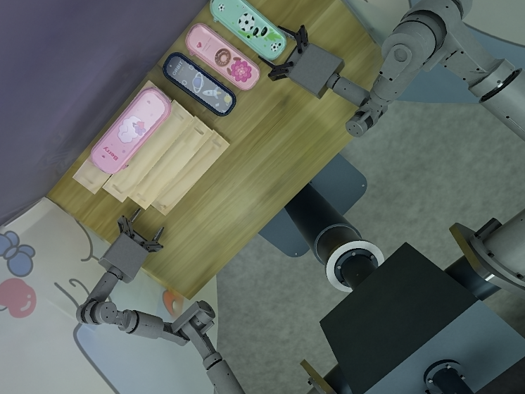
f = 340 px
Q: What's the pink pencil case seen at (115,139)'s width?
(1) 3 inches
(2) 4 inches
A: (1) 3 inches
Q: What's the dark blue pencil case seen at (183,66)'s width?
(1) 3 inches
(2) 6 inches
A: (1) 3 inches
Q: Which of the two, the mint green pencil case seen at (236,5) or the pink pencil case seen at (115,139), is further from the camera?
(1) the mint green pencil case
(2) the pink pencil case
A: (1) the mint green pencil case
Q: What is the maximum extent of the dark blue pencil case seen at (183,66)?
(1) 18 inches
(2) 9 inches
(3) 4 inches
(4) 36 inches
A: (2) 9 inches
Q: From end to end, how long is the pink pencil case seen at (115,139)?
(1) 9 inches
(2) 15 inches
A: (1) 9 inches
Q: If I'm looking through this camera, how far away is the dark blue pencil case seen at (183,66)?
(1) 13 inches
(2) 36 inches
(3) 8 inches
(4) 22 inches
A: (2) 36 inches
